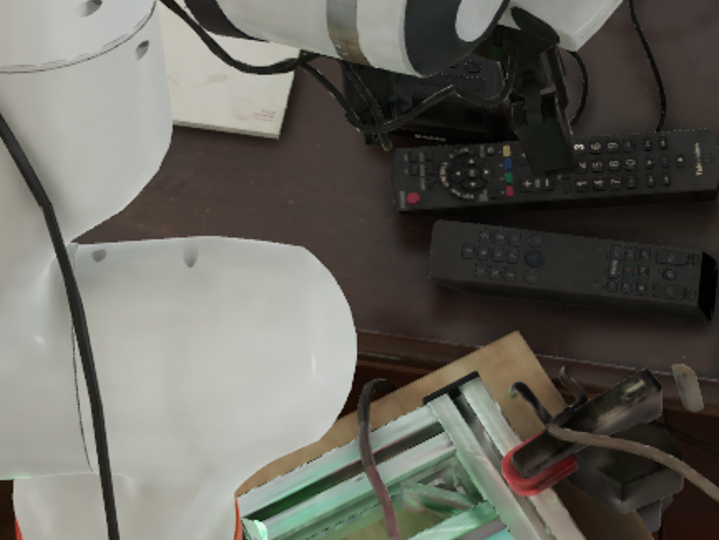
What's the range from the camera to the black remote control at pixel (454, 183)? ~2.13 metres.
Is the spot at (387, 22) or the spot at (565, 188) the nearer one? The spot at (387, 22).
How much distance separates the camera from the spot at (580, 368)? ~2.05 metres.
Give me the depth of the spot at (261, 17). ~1.81 metres.
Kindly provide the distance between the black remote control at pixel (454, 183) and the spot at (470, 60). ~0.09 metres.
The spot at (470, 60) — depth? ~2.16 metres.
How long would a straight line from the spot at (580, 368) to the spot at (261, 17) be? ~0.37 metres.
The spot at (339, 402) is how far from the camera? ~1.56 metres.
